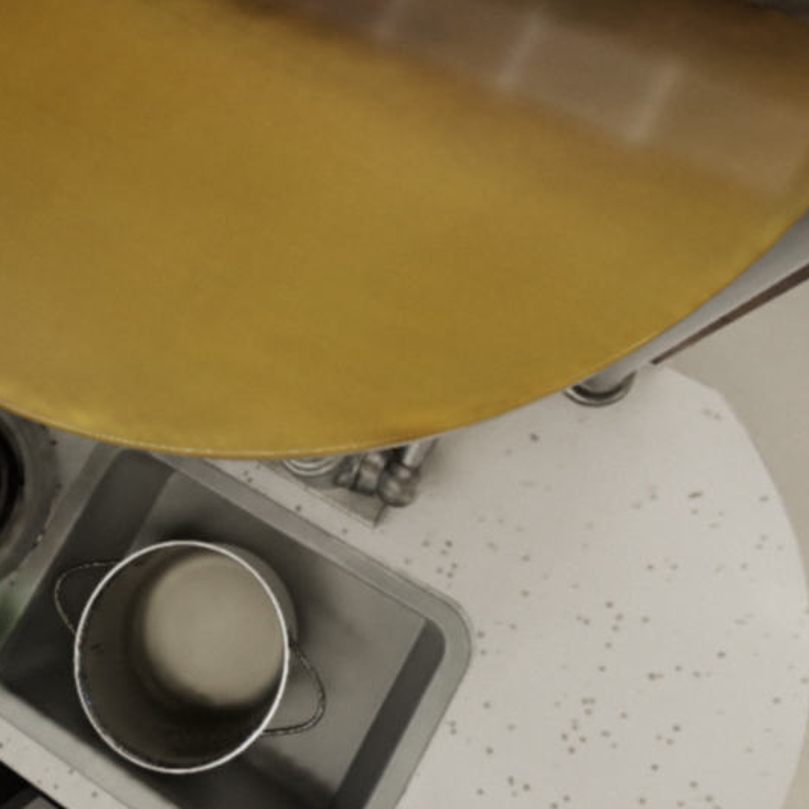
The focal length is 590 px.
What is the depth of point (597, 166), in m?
0.11
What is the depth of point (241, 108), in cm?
11.5
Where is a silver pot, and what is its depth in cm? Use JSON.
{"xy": [220, 619], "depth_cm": 40.5}
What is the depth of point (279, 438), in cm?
10.4
